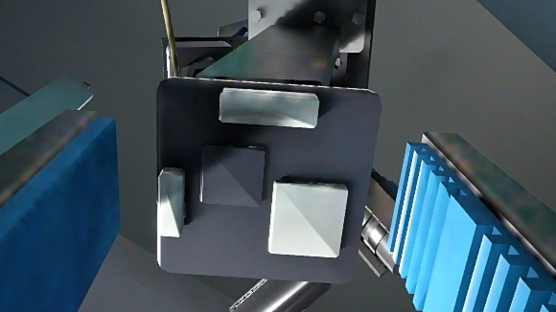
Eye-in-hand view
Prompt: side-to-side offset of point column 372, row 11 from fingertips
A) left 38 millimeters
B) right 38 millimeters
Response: B) right 38 millimeters

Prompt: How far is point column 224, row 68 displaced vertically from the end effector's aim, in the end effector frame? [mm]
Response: Up 17 millimeters

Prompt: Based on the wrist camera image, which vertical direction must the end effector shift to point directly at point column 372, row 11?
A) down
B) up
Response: B) up

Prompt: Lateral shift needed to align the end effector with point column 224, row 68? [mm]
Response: Left 6 millimeters

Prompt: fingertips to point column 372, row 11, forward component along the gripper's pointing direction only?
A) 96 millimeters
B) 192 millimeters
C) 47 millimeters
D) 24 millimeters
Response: A) 96 millimeters

